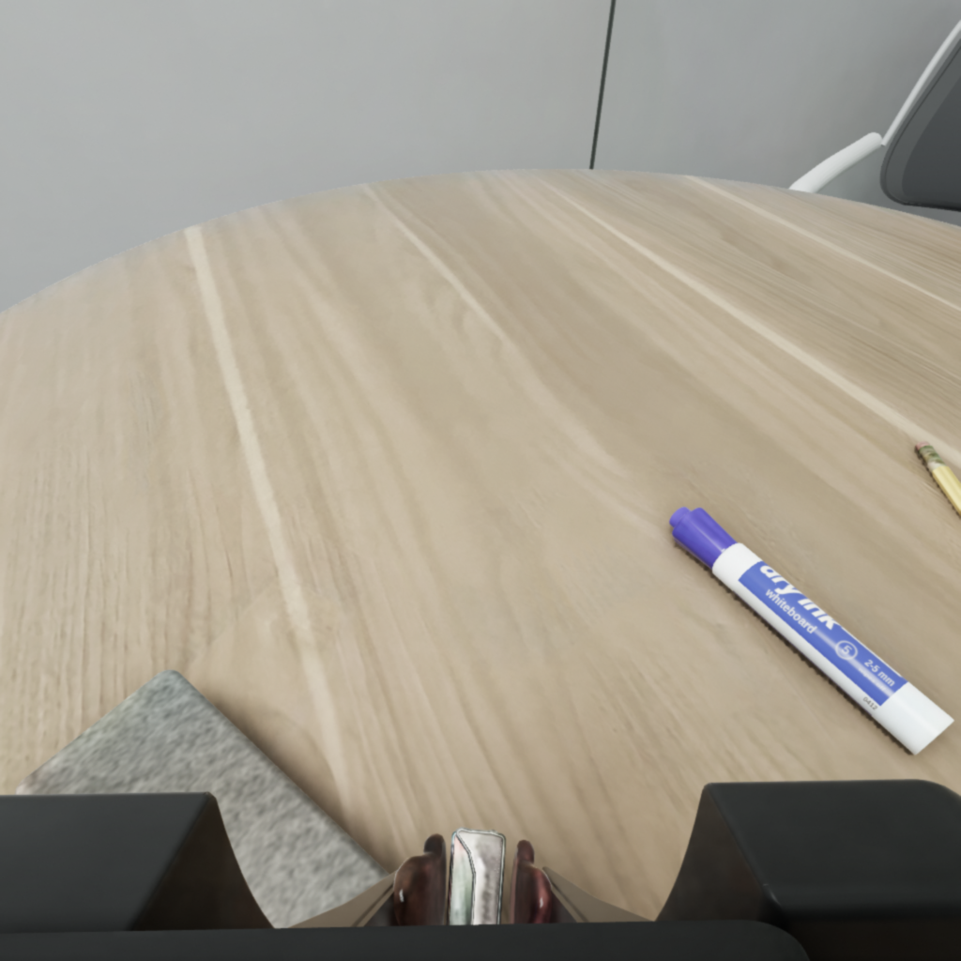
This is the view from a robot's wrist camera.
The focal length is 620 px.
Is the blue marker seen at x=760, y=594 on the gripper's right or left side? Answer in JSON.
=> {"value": "right"}
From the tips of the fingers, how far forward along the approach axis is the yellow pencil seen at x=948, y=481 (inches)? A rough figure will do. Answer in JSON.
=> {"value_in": 7}
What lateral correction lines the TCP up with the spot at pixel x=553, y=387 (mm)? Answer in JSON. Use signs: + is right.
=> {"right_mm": 50}
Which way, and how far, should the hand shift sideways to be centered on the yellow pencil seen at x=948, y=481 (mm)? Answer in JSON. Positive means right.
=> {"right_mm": 238}
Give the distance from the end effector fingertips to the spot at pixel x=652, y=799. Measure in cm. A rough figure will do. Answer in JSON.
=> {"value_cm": 9}
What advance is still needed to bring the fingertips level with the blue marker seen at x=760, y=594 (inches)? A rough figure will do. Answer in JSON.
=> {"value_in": 5}
